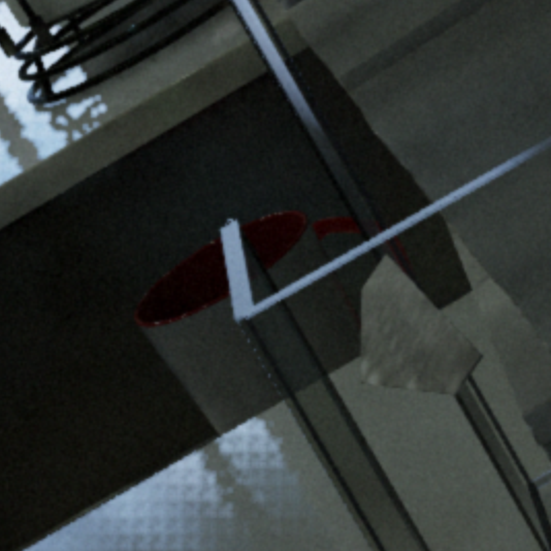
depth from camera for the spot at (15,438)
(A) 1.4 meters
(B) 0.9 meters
(A)
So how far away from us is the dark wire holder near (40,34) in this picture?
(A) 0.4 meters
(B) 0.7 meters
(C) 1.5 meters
(C)
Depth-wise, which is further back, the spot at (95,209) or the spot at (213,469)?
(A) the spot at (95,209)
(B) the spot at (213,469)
(A)
